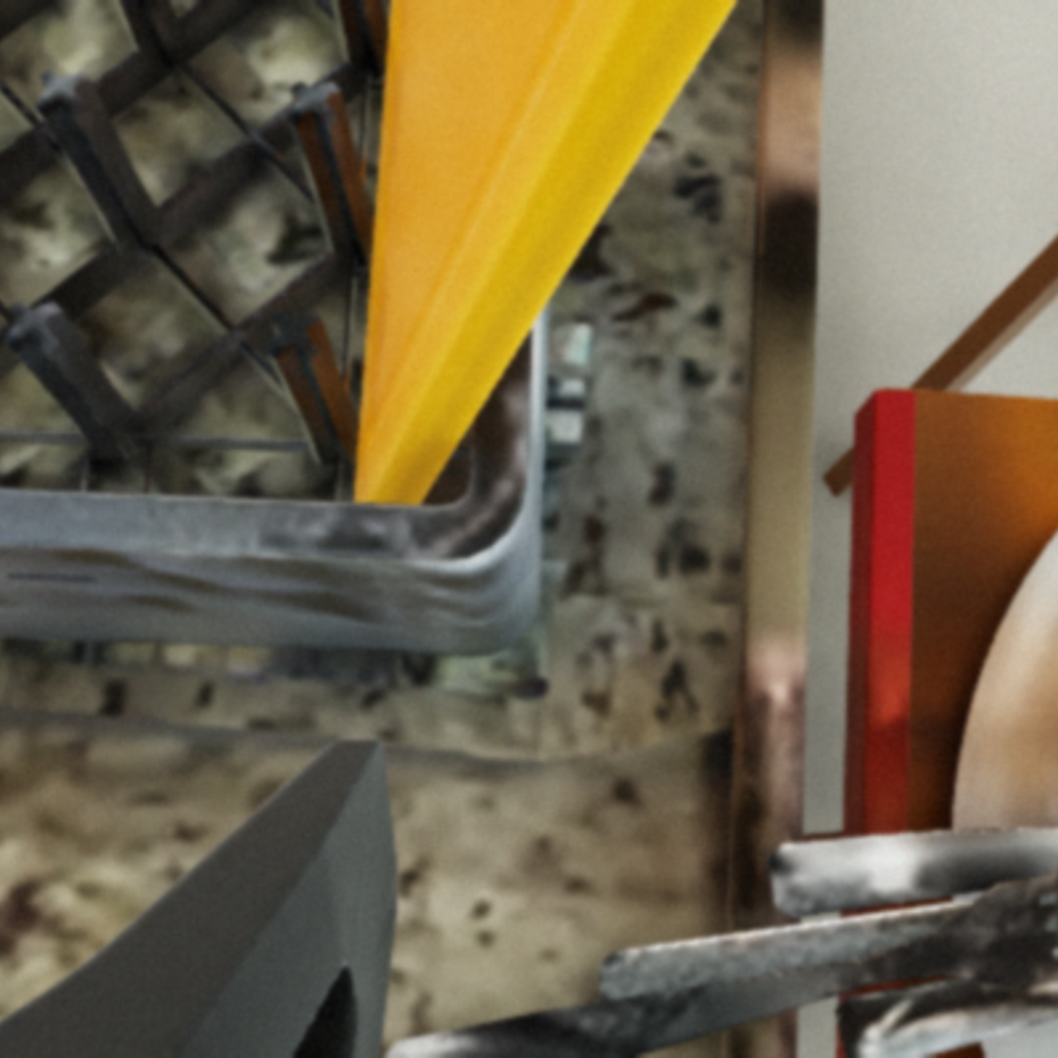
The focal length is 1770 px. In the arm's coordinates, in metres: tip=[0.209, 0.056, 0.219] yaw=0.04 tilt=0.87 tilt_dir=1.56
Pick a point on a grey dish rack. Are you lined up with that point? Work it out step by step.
Grey dish rack: at (313, 546)
Going straight down, the gripper lands at: (628, 968)
Error right in the image ≈ -0.065 m
Error up in the image ≈ 0.075 m
Image right, in the arm's axes = (cos(yaw), sin(yaw)) = (cos(0.04), sin(0.04)) = (0.999, 0.040)
Image up, in the arm's axes = (-sin(yaw), cos(yaw)) = (-0.040, 0.999)
Move = error right · image right + error up · image up = -0.065 · (0.999, 0.040) + 0.075 · (-0.040, 0.999) = (-0.068, 0.072) m
Goal = tip + move = (0.209, 0.056) + (-0.068, 0.072) = (0.141, 0.128) m
Length of the move = √((-0.068)² + 0.072²) = 0.099 m
Lined up (within 0.02 m)? 0.099 ≥ 0.02, so no
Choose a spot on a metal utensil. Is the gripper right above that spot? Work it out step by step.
Metal utensil: at (1017, 916)
Going straight down, the gripper lands at: (628, 968)
Error right in the image ≈ 0.088 m
Error up in the image ≈ 0.013 m
Image right, in the arm's axes = (cos(yaw), sin(yaw)) = (cos(0.04), sin(0.04)) = (0.999, 0.040)
Image up, in the arm's axes = (-sin(yaw), cos(yaw)) = (-0.040, 0.999)
Move = error right · image right + error up · image up = 0.088 · (0.999, 0.040) + 0.013 · (-0.040, 0.999) = (0.087, 0.017) m
Goal = tip + move = (0.209, 0.056) + (0.087, 0.017) = (0.296, 0.073) m
Length of the move = √(0.087² + 0.017²) = 0.089 m
Lined up (within 0.02 m)? 0.089 ≥ 0.02, so no
